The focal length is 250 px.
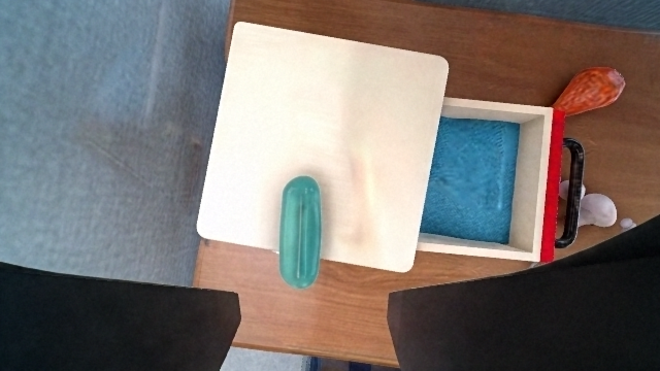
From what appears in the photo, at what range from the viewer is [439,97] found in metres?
0.17

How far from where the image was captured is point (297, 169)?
0.552 feet

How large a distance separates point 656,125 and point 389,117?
0.33m

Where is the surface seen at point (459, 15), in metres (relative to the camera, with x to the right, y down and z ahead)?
(0.140, -0.183, 0.273)

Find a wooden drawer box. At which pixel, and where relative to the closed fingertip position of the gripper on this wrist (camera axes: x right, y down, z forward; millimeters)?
(333, 134), offset (8, -75, 82)

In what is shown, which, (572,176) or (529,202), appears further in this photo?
(572,176)

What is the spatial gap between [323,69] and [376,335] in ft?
0.86

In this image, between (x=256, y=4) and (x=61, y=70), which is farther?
(x=256, y=4)

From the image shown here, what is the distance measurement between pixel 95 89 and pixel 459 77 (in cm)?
32.9

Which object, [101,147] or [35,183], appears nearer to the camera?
[35,183]

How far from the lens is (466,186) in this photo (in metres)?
0.21

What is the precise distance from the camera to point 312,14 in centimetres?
27.3

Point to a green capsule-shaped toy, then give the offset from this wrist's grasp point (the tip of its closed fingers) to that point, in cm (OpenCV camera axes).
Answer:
(306,209), offset (-0.8, -2.8, 5.5)

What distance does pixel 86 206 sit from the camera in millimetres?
192

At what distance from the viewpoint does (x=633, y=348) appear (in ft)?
0.06

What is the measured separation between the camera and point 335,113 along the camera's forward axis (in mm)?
169

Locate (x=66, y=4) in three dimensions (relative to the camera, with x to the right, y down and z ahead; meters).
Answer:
(-0.178, -0.122, 0.170)

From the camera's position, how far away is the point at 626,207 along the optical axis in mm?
269

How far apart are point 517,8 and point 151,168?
0.42 metres
